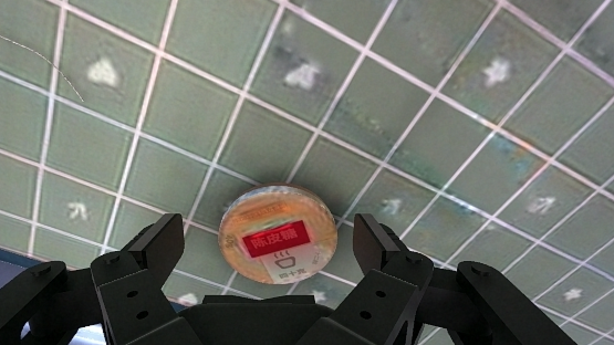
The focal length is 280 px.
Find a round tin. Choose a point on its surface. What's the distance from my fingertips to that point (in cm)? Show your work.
Where the fingertips would meet: at (268, 226), depth: about 14.4 cm
Round tin: at (303, 228), depth: about 18.0 cm
Ahead = object depth - fingertip depth = 18.0 - 14.4 = 3.6 cm
Right of the fingertips: about 2.1 cm
Down from the fingertips: about 0.9 cm
Total distance = sqrt(ahead^2 + right^2 + down^2) = sqrt(3.6^2 + 2.1^2 + 0.9^2) = 4.3 cm
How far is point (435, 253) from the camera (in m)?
0.210
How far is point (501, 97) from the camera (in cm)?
15.8
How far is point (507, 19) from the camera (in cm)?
14.0
